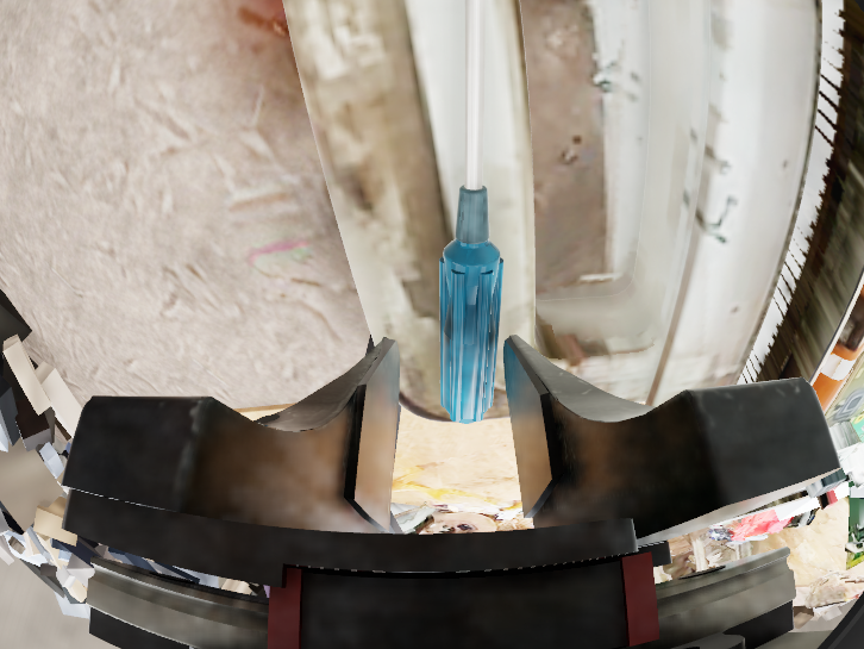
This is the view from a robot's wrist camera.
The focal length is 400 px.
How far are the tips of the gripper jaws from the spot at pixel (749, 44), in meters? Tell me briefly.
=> Around 0.14 meters to the spot at pixel (749, 44).
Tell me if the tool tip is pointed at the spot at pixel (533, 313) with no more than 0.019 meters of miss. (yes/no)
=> No
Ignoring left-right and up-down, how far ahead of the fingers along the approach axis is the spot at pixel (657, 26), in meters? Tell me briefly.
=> 0.08 meters from the fingertips.
